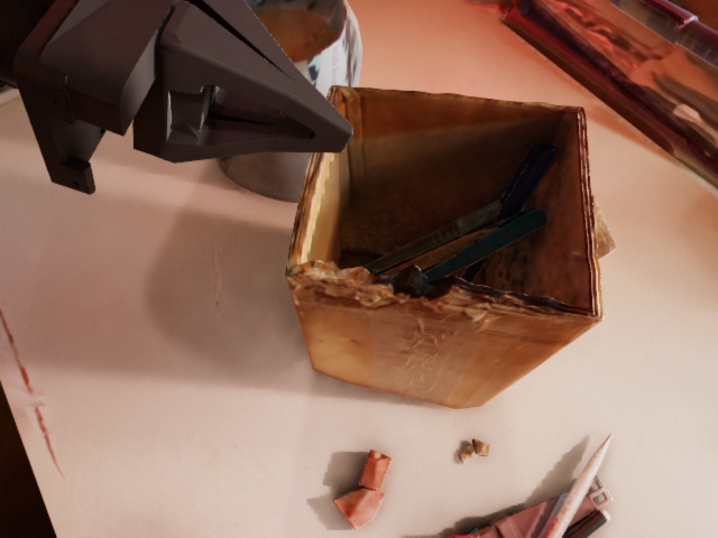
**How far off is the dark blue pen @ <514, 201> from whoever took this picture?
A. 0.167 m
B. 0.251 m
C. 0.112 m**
B

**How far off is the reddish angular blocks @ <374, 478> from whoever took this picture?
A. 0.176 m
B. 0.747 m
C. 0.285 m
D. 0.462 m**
C

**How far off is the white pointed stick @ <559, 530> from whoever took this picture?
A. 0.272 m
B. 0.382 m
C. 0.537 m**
A

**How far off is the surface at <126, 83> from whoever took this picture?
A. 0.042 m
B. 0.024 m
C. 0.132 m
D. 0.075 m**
C

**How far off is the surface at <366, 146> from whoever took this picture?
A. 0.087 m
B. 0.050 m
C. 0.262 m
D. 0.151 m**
C

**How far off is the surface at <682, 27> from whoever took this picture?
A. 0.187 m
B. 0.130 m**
A

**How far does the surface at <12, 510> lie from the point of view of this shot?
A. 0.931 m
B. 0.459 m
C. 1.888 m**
A

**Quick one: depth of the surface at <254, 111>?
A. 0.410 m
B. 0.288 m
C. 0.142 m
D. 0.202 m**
D

